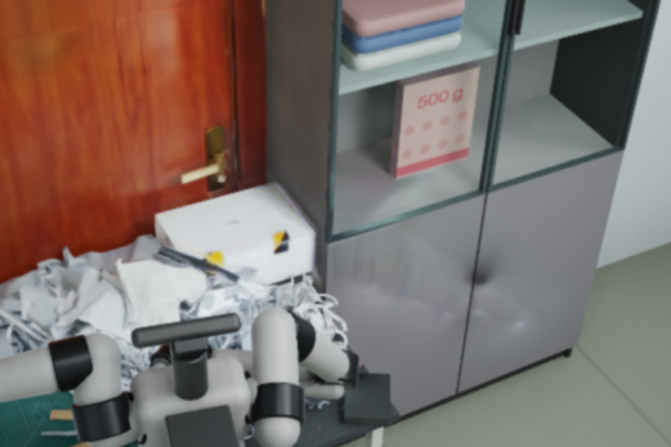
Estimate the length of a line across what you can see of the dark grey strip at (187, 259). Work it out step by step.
Actual size ≈ 20.7 cm
Edge pixels: (158, 249), (239, 277)
Size in pixels = √((239 - 158)² + (277 - 249)²) = 86 px
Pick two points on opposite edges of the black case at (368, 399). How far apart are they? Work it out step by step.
Actual size ≈ 10.4 cm
Edge pixels: (344, 398), (390, 400)
Size in pixels = √((390 - 344)² + (400 - 398)²) = 46 px
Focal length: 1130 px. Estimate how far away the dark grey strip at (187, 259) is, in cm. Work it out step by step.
Depth = focal length × actual size / size in pixels = 1130 × 20.7 / 86 = 272.0 cm
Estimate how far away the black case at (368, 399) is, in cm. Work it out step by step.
Depth = focal length × actual size / size in pixels = 1130 × 10.4 / 46 = 255.5 cm
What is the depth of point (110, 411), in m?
1.894
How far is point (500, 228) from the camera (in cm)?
313.7
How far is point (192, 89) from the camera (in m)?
2.757
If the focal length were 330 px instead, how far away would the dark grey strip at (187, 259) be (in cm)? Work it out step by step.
Depth = focal length × actual size / size in pixels = 330 × 20.7 / 86 = 79.4 cm
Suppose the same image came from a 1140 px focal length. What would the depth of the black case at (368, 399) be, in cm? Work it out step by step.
Depth = focal length × actual size / size in pixels = 1140 × 10.4 / 46 = 257.7 cm
